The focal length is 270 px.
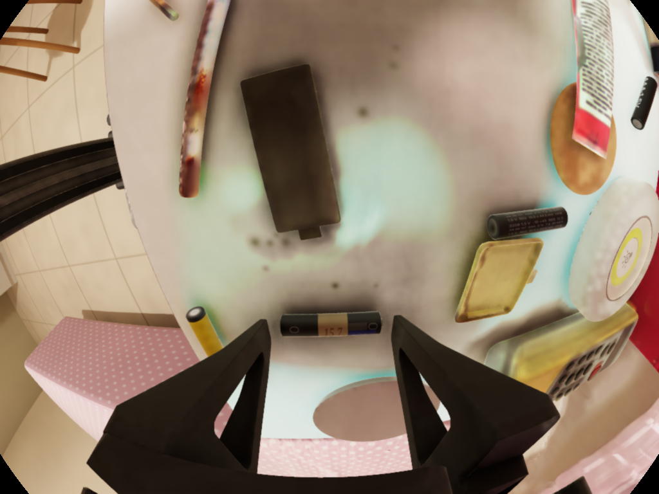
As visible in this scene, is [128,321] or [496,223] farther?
[128,321]

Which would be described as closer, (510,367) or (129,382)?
(510,367)

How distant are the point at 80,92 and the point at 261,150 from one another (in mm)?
1279

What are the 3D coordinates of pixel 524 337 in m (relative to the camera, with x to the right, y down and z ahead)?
(0.117, 0.054, 0.125)

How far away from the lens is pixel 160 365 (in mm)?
700

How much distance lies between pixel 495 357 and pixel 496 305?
3.6 centimetres

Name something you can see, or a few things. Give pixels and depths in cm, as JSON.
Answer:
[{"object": "black battery", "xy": [289, 322], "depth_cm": 11.1}, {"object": "long thin strip", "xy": [191, 120], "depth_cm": 7.6}, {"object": "round light", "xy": [612, 256], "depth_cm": 8.2}, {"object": "white cream tube", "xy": [589, 132], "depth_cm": 6.7}, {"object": "round cover", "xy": [369, 419], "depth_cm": 15.2}, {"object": "yellow plastic battery cover", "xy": [503, 280], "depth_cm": 10.6}]

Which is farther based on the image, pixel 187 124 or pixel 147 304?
pixel 147 304

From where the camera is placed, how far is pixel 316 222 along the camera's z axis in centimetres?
9.7

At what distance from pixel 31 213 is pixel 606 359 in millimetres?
658

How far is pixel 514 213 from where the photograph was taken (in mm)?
92

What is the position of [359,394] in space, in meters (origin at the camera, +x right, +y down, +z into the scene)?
(0.017, 0.085, 0.138)

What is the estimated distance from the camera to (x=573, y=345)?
0.343 ft

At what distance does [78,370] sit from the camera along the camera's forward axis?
0.626 metres

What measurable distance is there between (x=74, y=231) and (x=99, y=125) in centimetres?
55.4

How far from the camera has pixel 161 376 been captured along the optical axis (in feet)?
2.162

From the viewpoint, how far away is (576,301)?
0.105 meters

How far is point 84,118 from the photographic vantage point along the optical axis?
671 mm
